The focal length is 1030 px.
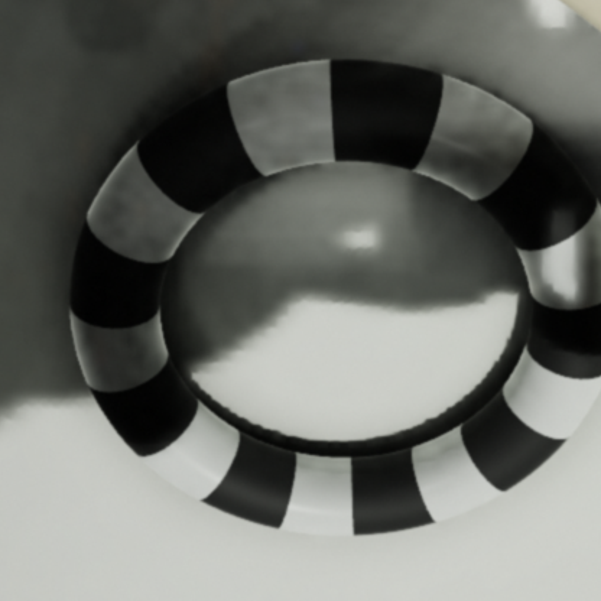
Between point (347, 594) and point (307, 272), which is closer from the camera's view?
point (307, 272)

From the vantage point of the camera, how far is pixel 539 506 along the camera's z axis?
5.36 inches

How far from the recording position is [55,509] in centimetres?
13.9

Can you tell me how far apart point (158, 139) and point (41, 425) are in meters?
0.047

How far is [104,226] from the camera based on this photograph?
106 millimetres

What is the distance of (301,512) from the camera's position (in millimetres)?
125

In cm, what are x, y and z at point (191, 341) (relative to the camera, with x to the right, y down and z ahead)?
(-1.3, 0.5, 12.3)

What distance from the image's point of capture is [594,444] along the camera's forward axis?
130 millimetres

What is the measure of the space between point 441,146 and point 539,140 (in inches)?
0.41

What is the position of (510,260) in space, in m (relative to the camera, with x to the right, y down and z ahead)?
(0.024, -0.004, 0.116)

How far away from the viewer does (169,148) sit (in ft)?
0.331

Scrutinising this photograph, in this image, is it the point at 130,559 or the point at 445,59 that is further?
the point at 130,559

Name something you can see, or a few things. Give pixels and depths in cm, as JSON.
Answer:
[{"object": "striped ring", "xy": [119, 346], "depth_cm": 11.2}]

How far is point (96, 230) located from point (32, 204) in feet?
0.039

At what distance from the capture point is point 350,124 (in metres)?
0.098

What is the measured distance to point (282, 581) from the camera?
14.5cm
